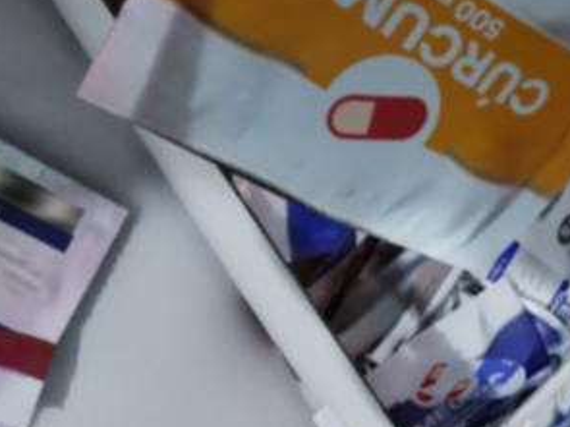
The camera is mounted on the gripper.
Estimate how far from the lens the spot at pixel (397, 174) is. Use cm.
15.3 cm
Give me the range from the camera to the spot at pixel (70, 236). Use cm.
26.8 cm
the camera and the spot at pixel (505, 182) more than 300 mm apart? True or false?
False
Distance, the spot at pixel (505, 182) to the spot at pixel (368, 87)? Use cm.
3.7 cm
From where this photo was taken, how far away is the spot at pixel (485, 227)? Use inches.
6.6 in
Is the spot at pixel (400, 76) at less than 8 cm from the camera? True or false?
False
